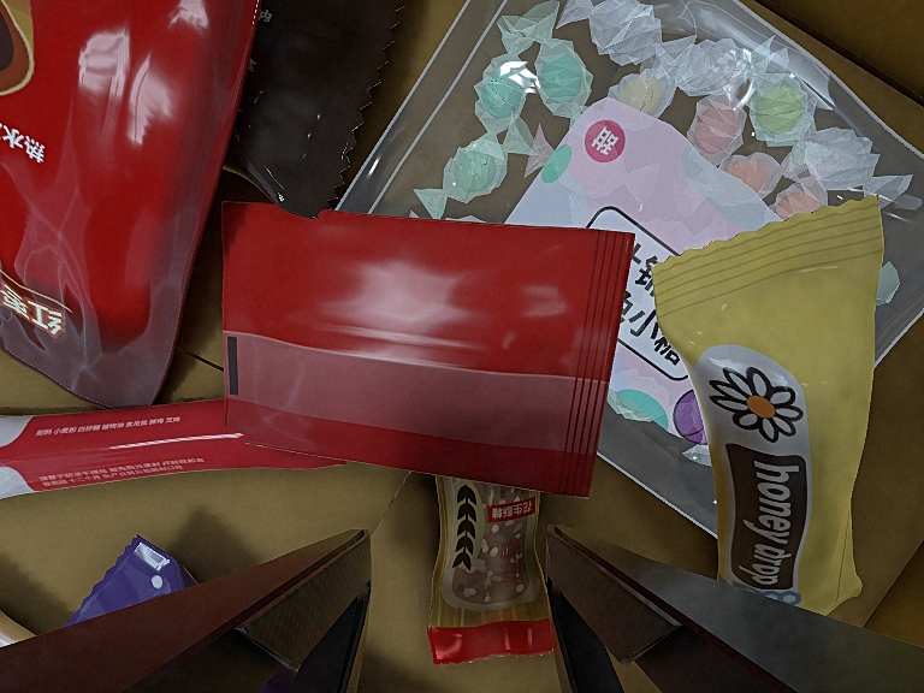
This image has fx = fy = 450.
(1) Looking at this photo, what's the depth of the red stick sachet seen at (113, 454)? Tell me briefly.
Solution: It's about 0.103 m away.
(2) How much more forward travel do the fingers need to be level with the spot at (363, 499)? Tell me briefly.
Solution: Roughly 0.017 m.
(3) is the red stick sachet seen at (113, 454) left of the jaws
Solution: yes
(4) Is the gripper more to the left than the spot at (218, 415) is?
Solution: no
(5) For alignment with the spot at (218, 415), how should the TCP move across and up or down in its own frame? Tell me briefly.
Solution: Move 0.057 m left and 0.031 m up.
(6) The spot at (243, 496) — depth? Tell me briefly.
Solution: Roughly 0.115 m from the viewpoint.
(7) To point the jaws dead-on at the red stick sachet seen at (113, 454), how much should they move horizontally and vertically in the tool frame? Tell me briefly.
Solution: Shift 0.081 m left and 0.022 m up.
